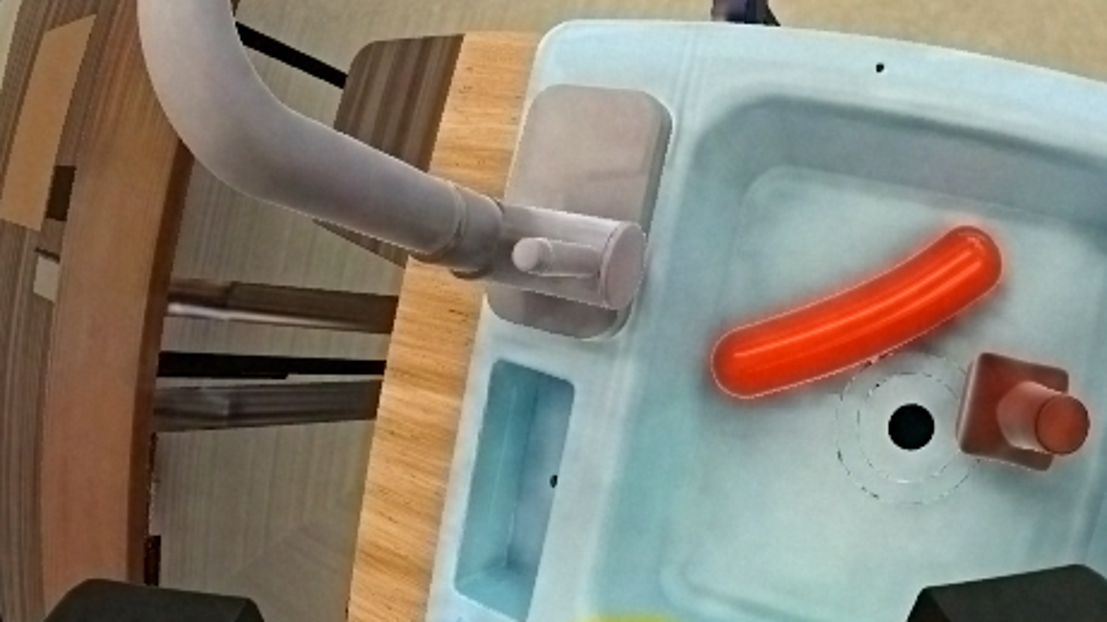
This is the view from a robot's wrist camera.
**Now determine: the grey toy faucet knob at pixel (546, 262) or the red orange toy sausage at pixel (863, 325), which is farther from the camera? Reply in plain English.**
Farther: the red orange toy sausage

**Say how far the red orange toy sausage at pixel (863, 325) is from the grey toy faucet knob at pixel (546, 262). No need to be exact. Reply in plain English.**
Straight line: 13 cm.

